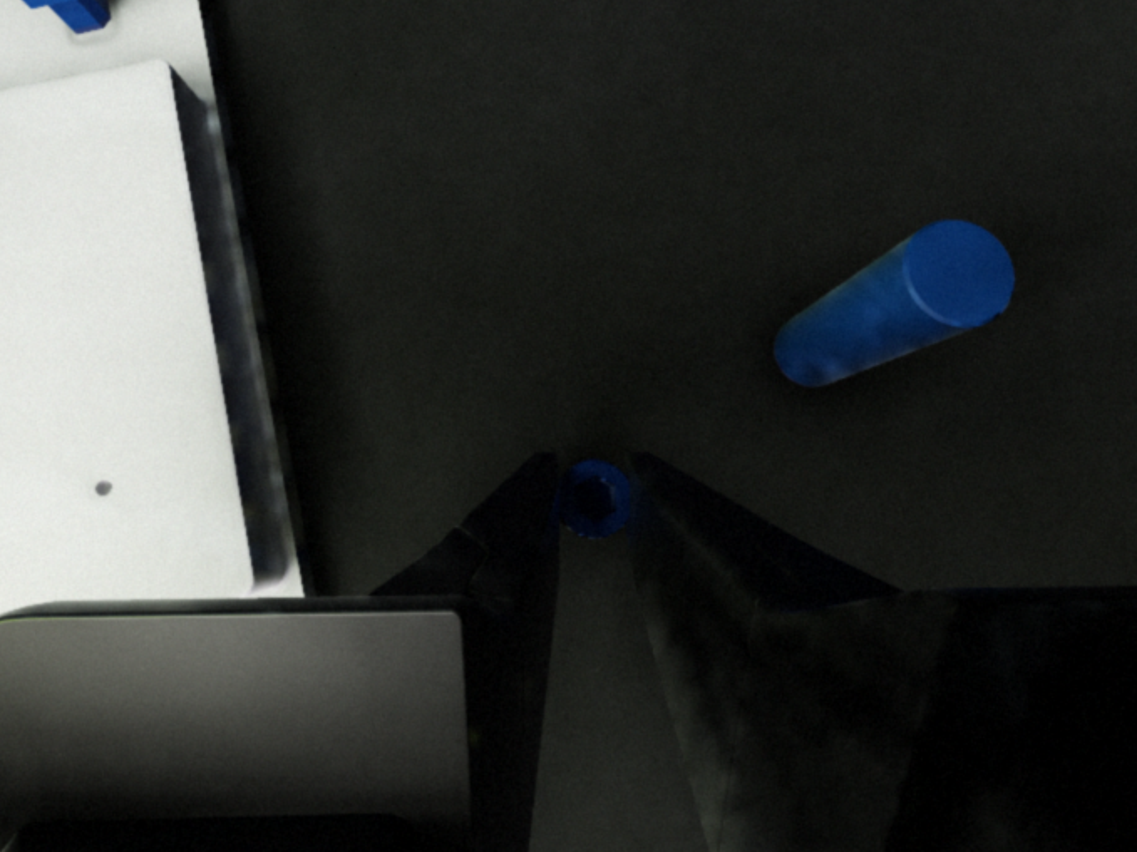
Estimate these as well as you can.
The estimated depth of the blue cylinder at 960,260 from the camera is 3.4 inches.
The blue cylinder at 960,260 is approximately 0.6 inches in width.
